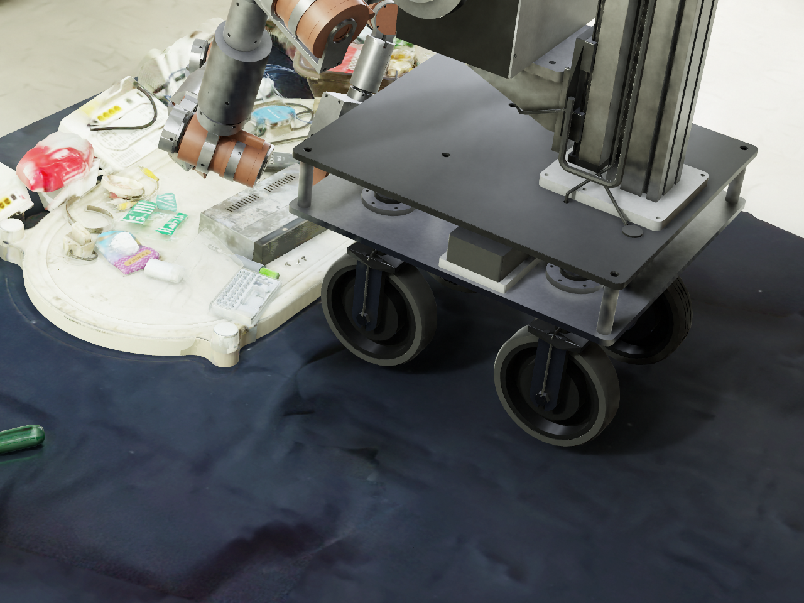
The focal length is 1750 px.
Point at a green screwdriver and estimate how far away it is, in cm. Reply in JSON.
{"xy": [12, 441], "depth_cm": 244.2}
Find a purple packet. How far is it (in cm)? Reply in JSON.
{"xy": [119, 250], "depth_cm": 281.9}
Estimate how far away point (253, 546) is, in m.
2.347
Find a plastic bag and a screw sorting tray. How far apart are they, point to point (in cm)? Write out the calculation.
Plastic bag: pixel (155, 219), depth ≈ 292.0 cm
Screw sorting tray: pixel (227, 298), depth ≈ 272.4 cm
Difference across the image ≈ 19.2 cm
Depth difference = 292.0 - 272.4 = 19.6 cm
Straight-line distance = √(difference across the image² + depth difference²) = √(19.2² + 19.6²) = 27.4 cm
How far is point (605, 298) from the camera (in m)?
2.272
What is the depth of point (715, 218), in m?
2.574
